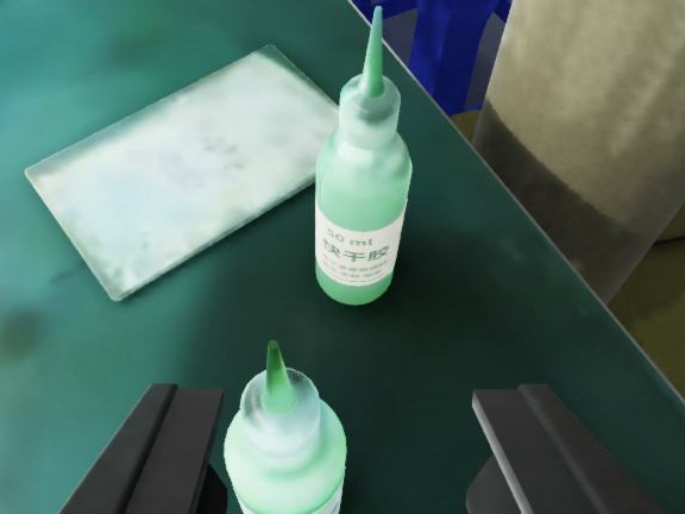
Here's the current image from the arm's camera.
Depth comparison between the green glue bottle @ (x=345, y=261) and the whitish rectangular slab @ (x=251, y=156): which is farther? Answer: The whitish rectangular slab.
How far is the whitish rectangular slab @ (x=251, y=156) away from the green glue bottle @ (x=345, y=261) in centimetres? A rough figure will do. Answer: Approximately 10 centimeters.
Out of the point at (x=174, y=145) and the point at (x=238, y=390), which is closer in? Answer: The point at (x=238, y=390).
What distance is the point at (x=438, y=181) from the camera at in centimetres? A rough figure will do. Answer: Approximately 35 centimeters.
